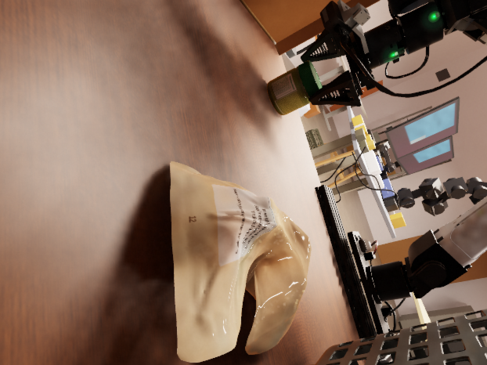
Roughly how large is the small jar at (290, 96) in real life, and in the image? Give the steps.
Actual span ≈ 6.5 cm
Opposite edges: (280, 75), (296, 109)
Apparent span = √((296 − 280)² + (109 − 75)²) = 38 px
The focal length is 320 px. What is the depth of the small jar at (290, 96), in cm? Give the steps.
Distance = focal length × actual span ÷ apparent span = 320 × 6.5 ÷ 38 = 54.7 cm
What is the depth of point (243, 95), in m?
0.447
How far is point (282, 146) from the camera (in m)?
0.530
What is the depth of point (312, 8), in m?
0.664
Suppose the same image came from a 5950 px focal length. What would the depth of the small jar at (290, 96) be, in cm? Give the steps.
Distance = focal length × actual span ÷ apparent span = 5950 × 6.5 ÷ 38 = 1017.8 cm
